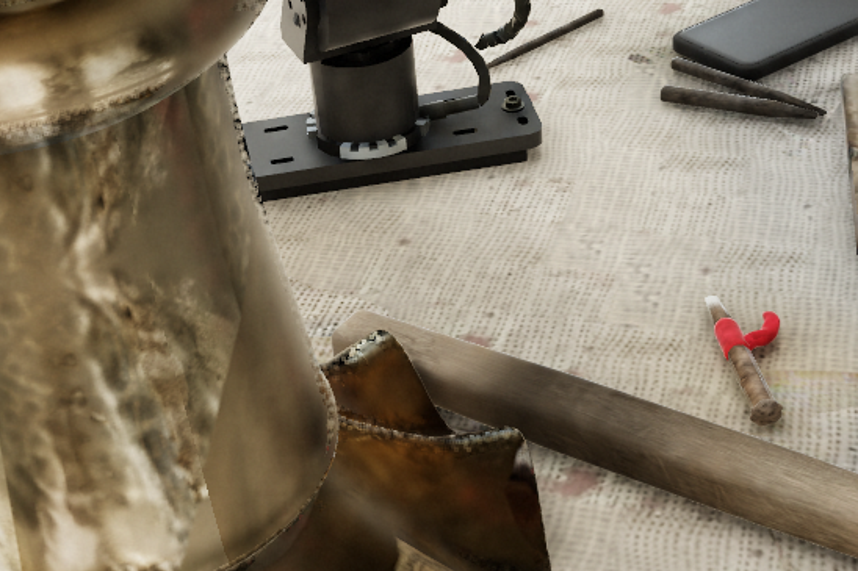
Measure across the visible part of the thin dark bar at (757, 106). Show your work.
True span ≈ 9.4 cm
Opposite edges: (661, 93), (818, 115)
Span in the image = √((818 - 661)² + (115 - 93)²) = 159 px
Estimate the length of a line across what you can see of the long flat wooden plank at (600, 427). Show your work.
True span ≈ 3.7 cm
Opposite edges: (588, 463), (614, 388)
Span in the image = √((614 - 588)² + (463 - 388)²) = 79 px
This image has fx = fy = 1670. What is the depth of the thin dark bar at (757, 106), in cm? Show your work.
Distance = focal length × true span / span in the image = 1670 × 9.4 / 159 = 98.7 cm
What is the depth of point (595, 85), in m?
1.05
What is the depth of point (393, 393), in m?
0.79
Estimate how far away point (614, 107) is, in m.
1.03
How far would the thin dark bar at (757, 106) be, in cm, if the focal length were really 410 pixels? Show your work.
Distance = focal length × true span / span in the image = 410 × 9.4 / 159 = 24.2 cm
